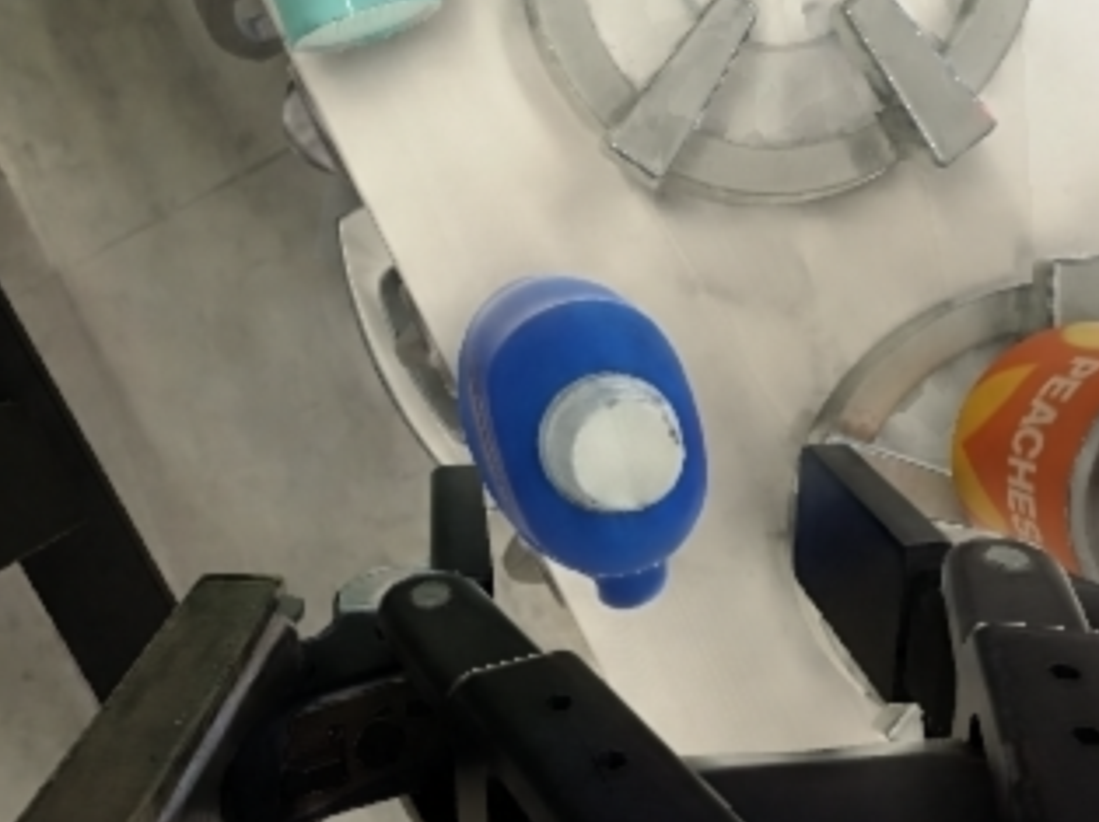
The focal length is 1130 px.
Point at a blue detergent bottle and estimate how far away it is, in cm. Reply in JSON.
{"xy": [554, 327], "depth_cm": 21.9}
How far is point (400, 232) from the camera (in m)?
0.306
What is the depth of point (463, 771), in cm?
10.5
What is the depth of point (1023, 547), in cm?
12.5
